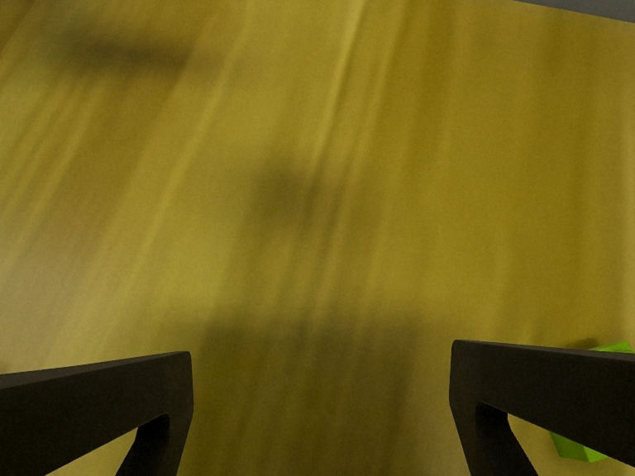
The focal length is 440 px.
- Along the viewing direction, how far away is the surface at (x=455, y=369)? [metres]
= 0.088
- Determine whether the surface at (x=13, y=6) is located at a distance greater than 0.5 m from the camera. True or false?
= False
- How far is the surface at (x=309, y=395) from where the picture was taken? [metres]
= 0.165
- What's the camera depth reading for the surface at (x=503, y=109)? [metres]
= 0.213
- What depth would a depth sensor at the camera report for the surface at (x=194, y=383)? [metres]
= 0.166
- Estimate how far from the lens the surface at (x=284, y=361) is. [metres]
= 0.169
